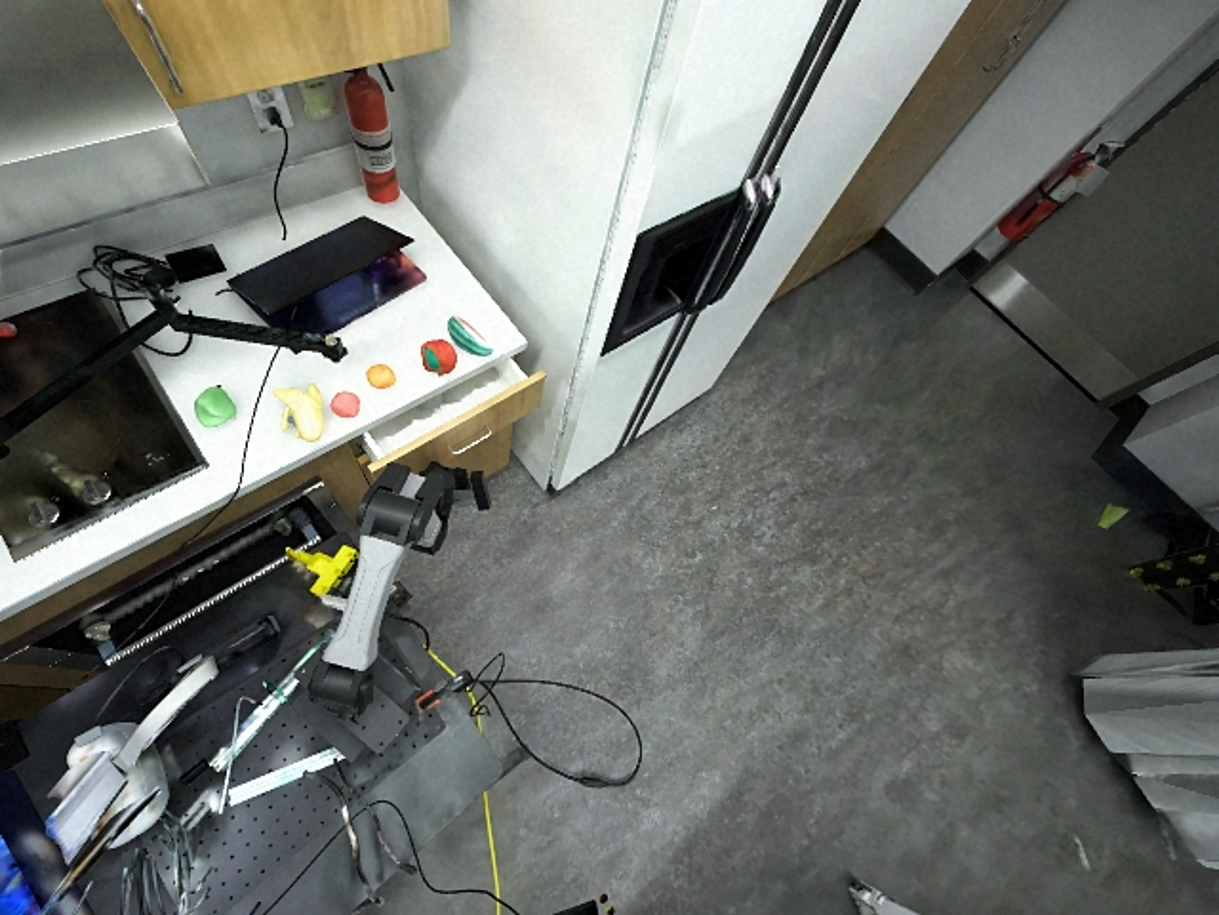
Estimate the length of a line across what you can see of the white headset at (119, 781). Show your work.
Physical span ~ 16.6 cm
Opposite edges: (66, 756), (165, 804)
Span in pixels = sqrt((165 - 66)**2 + (804 - 756)**2) = 110 px
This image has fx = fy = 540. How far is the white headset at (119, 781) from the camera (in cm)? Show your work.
Distance from the camera = focal length * physical span / span in pixels = 540 * 16.6 / 110 = 81.5 cm
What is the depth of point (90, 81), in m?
0.520
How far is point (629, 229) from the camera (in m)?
0.924
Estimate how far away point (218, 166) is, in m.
1.166
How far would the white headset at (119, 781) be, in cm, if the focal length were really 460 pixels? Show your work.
Distance from the camera = focal length * physical span / span in pixels = 460 * 16.6 / 110 = 69.4 cm
